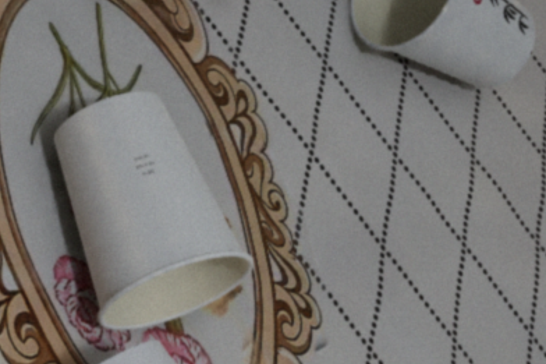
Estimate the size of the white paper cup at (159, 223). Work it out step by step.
Physical size ≈ 10.7 cm
Edge pixels: (128, 93), (181, 316)
Apparent size = √((181 - 128)² + (316 - 93)²) = 229 px
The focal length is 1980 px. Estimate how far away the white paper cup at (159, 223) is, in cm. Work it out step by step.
Distance from the camera = focal length × physical size / apparent size = 1980 × 10.7 / 229 = 92.5 cm
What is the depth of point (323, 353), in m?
0.983
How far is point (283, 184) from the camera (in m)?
1.011
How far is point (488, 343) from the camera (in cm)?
107.0
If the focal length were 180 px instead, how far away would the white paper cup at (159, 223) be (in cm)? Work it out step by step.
Distance from the camera = focal length × physical size / apparent size = 180 × 10.7 / 229 = 8.4 cm
